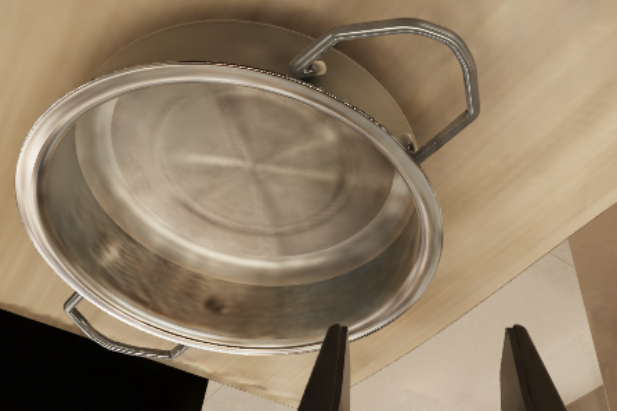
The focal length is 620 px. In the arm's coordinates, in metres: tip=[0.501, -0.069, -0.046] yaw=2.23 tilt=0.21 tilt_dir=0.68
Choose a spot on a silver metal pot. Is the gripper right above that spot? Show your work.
Silver metal pot: at (285, 205)
Spot straight below the gripper: (417, 165)
Gap right in the picture ~ -0.037 m
Gap up in the picture ~ -0.041 m
Picture right, in the arm's axes = (cos(yaw), sin(yaw)) = (cos(2.23), sin(2.23)) = (-0.612, 0.790)
Picture up, in the arm's axes = (-sin(yaw), cos(yaw)) = (-0.790, -0.612)
Move = gap right * picture right + gap up * picture up = -0.037 * (-0.612, 0.790) + (-0.041) * (-0.790, -0.612) = (0.055, -0.004) m
Target = tip + move = (0.501, -0.069) + (0.055, -0.004) = (0.556, -0.073) m
Length of the move = sqrt(0.055**2 + (-0.004)**2) = 0.055 m
Lined up (within 0.02 m)? 0.055 >= 0.02, so no
